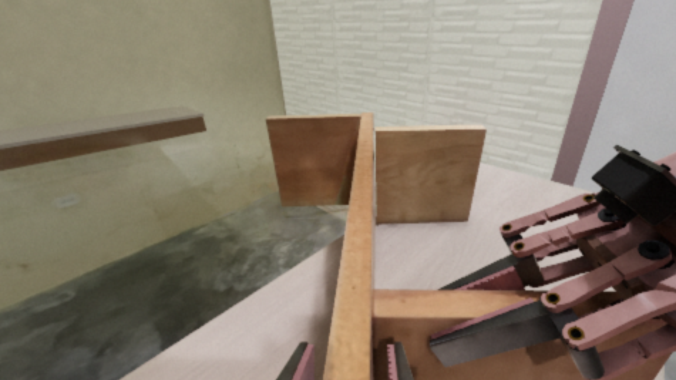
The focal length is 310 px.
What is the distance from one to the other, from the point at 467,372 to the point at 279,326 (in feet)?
0.831

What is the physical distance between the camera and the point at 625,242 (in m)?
0.132

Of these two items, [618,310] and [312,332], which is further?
[312,332]

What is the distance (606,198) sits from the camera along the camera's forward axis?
4.81 inches

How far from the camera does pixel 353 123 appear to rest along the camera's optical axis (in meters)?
0.534

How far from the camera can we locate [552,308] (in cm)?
12.8

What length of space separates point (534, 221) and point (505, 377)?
96mm

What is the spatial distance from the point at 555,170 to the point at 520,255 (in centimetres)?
138.4

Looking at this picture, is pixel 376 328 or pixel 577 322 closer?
pixel 577 322

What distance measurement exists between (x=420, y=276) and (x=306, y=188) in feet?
0.919

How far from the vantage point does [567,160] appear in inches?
46.87

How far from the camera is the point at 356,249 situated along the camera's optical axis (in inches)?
8.37

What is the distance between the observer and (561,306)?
12.7cm

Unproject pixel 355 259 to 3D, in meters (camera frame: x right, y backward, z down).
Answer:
(0.013, -0.204, 0.046)

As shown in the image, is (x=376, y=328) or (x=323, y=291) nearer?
(x=376, y=328)

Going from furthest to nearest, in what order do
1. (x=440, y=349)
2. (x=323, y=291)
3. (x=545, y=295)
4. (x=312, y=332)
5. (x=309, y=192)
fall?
(x=309, y=192) → (x=323, y=291) → (x=312, y=332) → (x=440, y=349) → (x=545, y=295)

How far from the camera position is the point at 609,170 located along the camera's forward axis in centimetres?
12.4

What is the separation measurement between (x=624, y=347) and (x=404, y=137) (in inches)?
14.27

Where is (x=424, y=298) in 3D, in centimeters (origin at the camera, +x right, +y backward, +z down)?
(5.0, -16.8, 6.1)

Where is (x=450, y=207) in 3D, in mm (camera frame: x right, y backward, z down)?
(199, -513, 30)

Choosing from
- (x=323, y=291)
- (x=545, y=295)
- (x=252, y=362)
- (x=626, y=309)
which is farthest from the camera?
(x=323, y=291)

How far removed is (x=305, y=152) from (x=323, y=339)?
12.64 inches

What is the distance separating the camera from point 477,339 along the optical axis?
148mm
